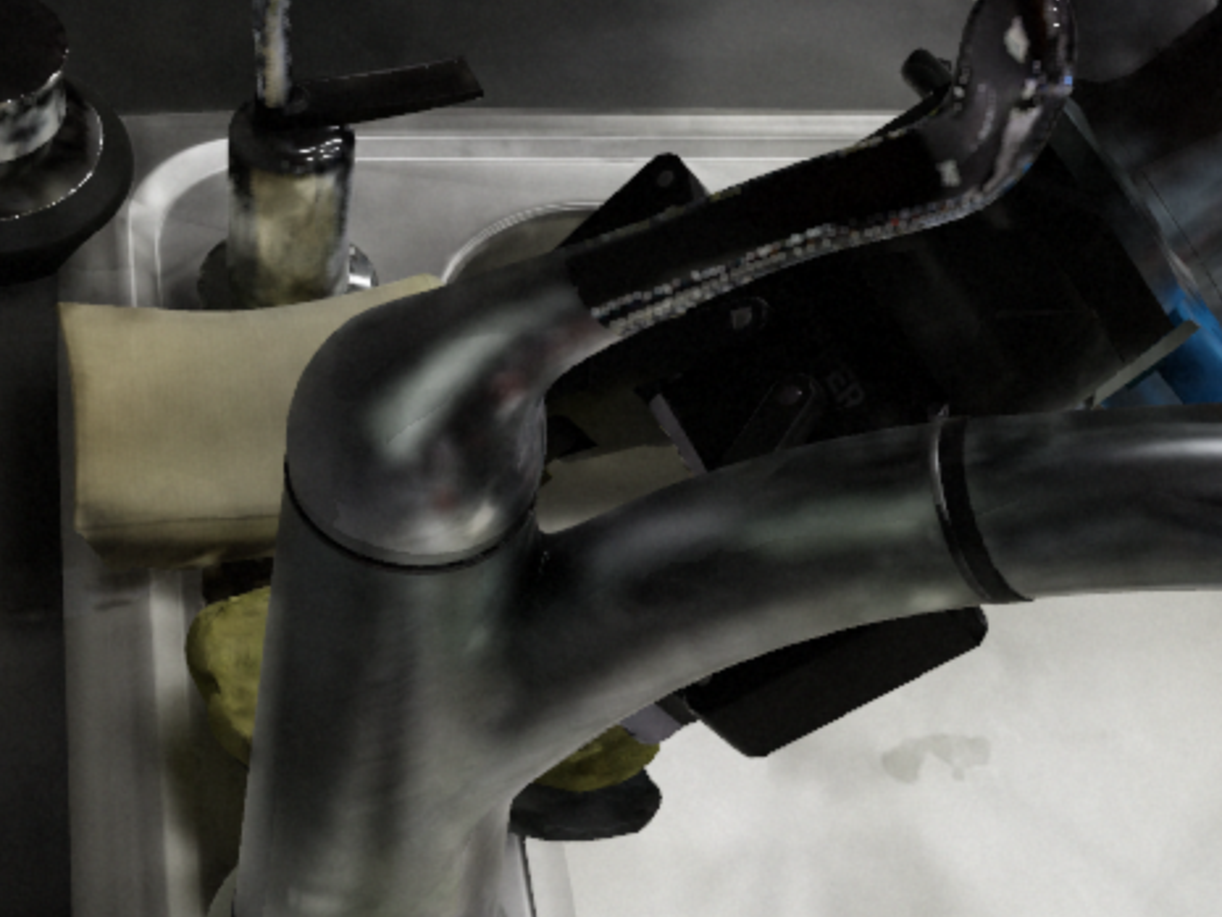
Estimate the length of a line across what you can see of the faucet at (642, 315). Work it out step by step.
Real size ≈ 13.4 cm
Edges: (297, 497), (1071, 90)
Size in pixels = √((1071 − 297)² + (497 − 90)²) = 874 px
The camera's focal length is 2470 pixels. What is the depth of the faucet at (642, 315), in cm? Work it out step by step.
Depth = focal length × real size ÷ size in pixels = 2470 × 13.4 ÷ 874 = 37.9 cm
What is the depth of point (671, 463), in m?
0.778
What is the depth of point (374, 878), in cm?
46.0
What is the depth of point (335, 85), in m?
0.613
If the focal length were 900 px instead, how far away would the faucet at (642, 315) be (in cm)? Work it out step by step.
Depth = focal length × real size ÷ size in pixels = 900 × 13.4 ÷ 874 = 13.8 cm
